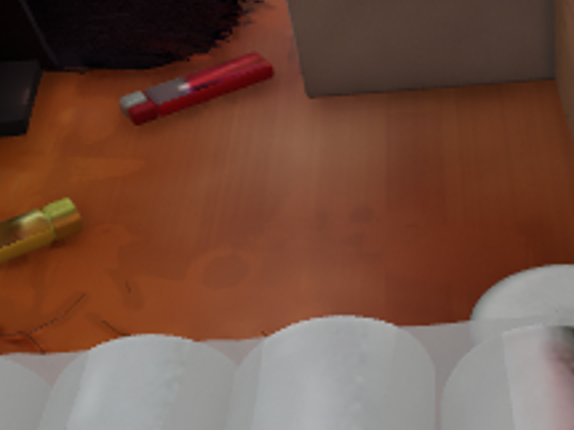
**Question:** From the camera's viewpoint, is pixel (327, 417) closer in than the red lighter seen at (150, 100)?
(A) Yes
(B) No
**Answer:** (A)

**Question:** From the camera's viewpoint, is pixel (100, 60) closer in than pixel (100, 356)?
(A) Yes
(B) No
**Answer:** (B)

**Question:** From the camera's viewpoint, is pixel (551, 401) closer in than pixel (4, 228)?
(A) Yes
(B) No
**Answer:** (A)

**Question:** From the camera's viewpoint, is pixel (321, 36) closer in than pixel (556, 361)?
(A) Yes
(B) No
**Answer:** (B)

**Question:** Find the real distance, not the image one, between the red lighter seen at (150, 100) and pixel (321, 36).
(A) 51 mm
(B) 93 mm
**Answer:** (B)

